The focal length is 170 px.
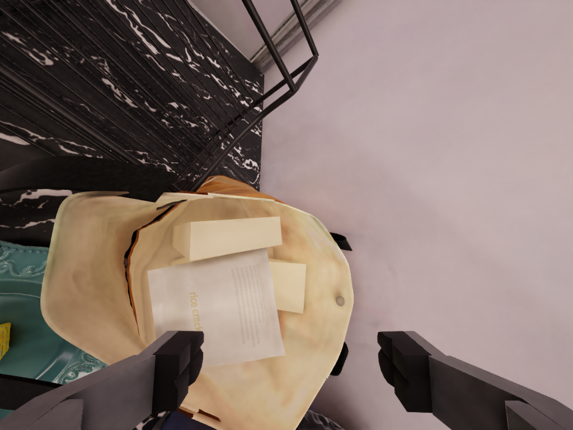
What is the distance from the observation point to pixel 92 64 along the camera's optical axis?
0.131 m

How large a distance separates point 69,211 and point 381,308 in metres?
0.333

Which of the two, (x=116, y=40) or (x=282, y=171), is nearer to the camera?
(x=116, y=40)

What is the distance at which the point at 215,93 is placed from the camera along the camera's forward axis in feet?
1.182

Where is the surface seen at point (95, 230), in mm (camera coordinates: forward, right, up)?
(125, -140, -11)

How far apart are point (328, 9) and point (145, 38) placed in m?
0.364

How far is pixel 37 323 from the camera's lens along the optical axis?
0.598 feet

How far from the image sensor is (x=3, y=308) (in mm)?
169

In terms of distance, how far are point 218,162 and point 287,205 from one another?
81 millimetres

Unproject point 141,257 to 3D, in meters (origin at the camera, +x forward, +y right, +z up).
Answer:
(0.242, -0.206, -0.061)

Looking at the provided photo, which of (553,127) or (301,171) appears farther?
(301,171)

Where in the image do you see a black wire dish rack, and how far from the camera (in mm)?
(206, 174), 159 mm

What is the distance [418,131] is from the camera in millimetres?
242

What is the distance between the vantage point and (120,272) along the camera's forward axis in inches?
7.50

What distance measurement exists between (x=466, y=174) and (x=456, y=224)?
0.202 feet

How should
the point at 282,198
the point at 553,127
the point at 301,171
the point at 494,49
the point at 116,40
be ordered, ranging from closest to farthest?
the point at 116,40, the point at 553,127, the point at 494,49, the point at 301,171, the point at 282,198

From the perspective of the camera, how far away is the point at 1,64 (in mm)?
89

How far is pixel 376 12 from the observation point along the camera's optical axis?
29.5 cm
